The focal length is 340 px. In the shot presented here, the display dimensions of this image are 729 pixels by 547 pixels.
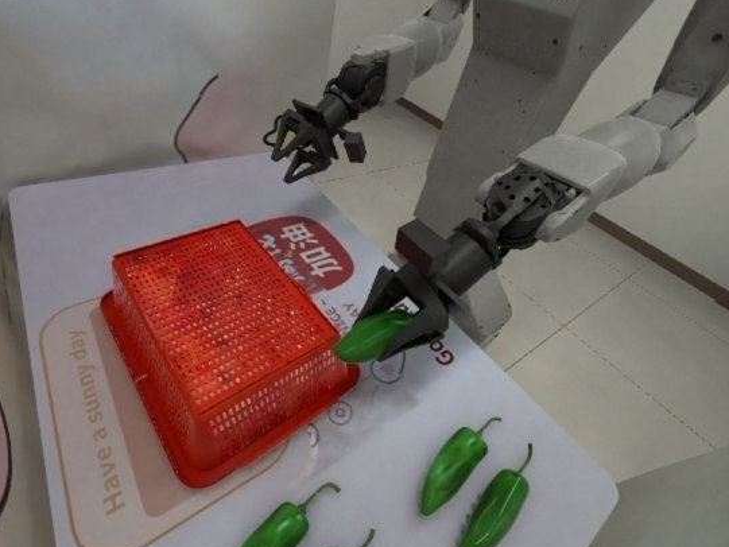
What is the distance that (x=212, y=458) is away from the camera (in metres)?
0.349

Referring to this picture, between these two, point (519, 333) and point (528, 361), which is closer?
point (528, 361)

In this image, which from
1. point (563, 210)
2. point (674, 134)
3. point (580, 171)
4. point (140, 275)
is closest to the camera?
point (563, 210)

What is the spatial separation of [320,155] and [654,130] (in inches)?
19.19

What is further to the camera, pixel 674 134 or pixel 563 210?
pixel 674 134

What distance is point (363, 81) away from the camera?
58.9cm

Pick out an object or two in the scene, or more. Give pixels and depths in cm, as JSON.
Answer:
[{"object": "red plastic basket", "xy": [206, 454], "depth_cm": 34.1}, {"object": "green pepper", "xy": [495, 500], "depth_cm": 37.7}]

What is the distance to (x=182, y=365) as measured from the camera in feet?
1.129

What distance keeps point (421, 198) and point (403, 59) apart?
332 mm

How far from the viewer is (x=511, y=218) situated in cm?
33.5

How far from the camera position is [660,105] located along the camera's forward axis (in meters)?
0.589

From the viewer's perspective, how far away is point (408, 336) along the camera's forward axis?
335 millimetres

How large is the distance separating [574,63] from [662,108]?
0.501ft

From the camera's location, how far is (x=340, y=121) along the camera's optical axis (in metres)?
0.592

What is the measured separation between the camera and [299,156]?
621mm

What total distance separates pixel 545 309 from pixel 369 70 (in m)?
1.664

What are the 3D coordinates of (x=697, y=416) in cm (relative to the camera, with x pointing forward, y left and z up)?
(155.2, -143.8, -63.8)

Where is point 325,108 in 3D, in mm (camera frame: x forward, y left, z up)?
(576, 71, 272)
